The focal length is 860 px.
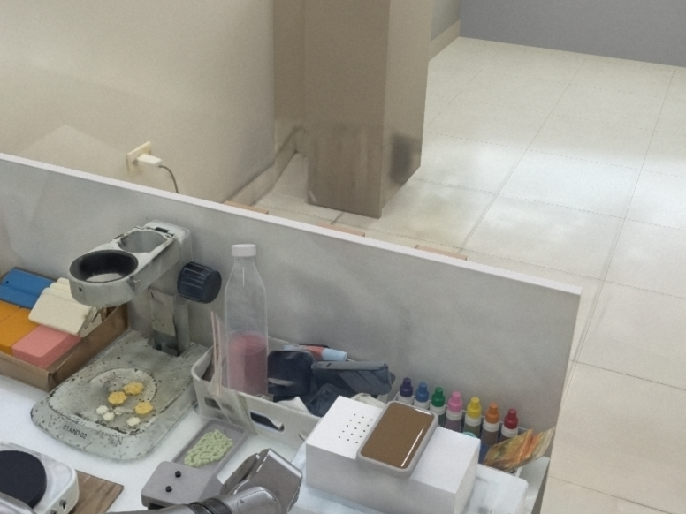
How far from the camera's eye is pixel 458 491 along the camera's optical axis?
841 mm

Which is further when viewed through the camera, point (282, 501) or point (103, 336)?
point (103, 336)

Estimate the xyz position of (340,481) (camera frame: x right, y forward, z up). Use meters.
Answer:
(-0.002, 0.893, -0.233)

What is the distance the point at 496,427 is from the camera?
106.4 cm

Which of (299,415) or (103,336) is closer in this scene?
(299,415)

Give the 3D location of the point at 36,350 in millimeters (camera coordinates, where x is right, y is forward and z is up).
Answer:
(-430, 1202, -131)

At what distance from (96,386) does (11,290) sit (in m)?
0.267

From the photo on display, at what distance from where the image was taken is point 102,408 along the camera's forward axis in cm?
110.4

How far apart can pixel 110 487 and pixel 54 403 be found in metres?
0.168

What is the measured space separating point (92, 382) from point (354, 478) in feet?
1.471

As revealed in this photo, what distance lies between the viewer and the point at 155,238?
3.713ft

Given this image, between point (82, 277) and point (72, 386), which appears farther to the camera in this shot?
point (72, 386)

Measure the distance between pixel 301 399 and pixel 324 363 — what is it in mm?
57

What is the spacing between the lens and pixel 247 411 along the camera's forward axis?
1.085m

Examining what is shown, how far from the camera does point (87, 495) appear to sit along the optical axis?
3.284ft

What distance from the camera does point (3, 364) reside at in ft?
3.874

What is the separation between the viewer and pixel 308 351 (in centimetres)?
109.6
